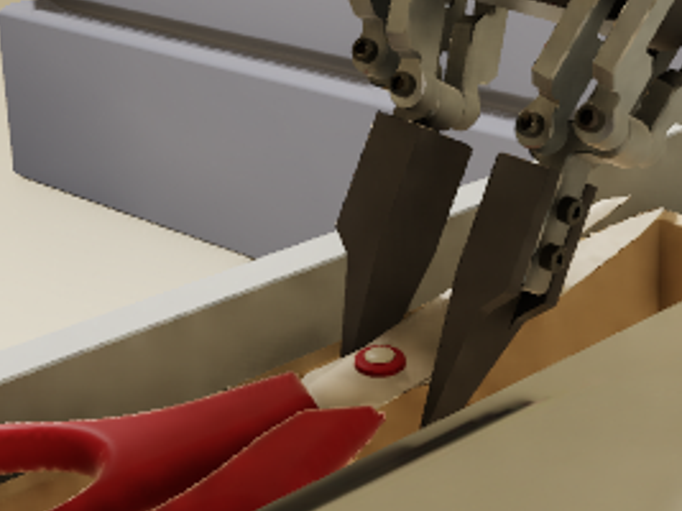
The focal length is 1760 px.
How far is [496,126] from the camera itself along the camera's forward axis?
204.4 centimetres

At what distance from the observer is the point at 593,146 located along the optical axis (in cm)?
34.2

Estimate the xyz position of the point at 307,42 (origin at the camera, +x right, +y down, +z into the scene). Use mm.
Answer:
(-43, -275, 2265)

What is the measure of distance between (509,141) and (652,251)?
1512 millimetres

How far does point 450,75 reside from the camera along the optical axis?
14.89 inches

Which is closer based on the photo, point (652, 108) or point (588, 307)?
point (652, 108)

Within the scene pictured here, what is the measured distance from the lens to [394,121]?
1.200 ft

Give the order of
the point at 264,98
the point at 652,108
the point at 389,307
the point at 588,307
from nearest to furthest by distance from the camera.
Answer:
the point at 652,108, the point at 389,307, the point at 588,307, the point at 264,98

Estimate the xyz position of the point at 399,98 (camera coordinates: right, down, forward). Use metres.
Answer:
(0.012, -0.033, 0.365)

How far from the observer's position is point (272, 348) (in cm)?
43.3

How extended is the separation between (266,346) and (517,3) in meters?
0.114

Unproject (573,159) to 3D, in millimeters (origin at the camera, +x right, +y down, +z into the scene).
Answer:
(46, -19, 347)

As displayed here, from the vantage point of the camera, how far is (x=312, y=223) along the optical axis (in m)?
2.328

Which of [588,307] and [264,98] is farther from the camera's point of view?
[264,98]

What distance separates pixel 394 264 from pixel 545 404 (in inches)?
2.96

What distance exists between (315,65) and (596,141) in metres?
1.997

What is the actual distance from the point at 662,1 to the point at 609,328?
19.9cm

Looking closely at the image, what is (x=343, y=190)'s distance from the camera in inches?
89.10

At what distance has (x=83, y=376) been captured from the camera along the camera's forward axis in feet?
1.297

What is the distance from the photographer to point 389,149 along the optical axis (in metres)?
0.365

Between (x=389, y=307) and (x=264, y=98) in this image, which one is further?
(x=264, y=98)

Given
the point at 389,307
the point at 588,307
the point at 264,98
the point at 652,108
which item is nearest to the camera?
the point at 652,108

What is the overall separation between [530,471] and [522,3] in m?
0.118
